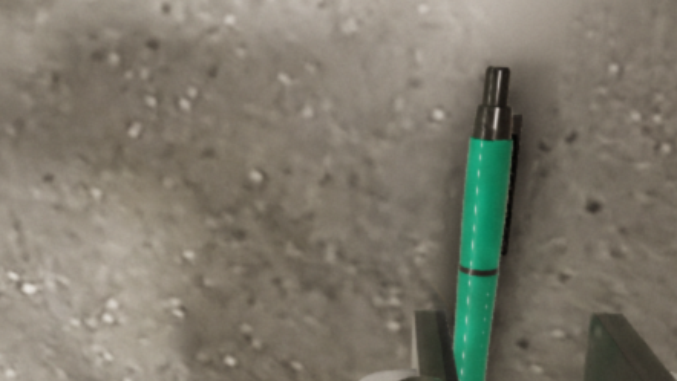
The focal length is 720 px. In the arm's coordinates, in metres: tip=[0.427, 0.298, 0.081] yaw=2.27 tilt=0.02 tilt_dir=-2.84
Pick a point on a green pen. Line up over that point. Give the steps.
Green pen: pixel (486, 149)
Going straight down, the gripper lands at: (491, 295)
Error right in the picture ≈ -0.004 m
Error up in the picture ≈ 0.040 m
Picture right, in the arm's axes = (cos(yaw), sin(yaw)) = (cos(2.27), sin(2.27)) = (-0.644, 0.765)
Picture up, in the arm's axes = (-sin(yaw), cos(yaw)) = (-0.765, -0.644)
Move = error right · picture right + error up · picture up = -0.004 · (-0.644, 0.765) + 0.040 · (-0.765, -0.644) = (-0.028, -0.029) m
New position = tip + move = (0.427, 0.298) + (-0.028, -0.029) = (0.399, 0.269) m
Length of the move = √((-0.028)² + (-0.029)²) = 0.040 m
Lined up before the move (within 0.02 m)? 0.040 ≥ 0.02, so no
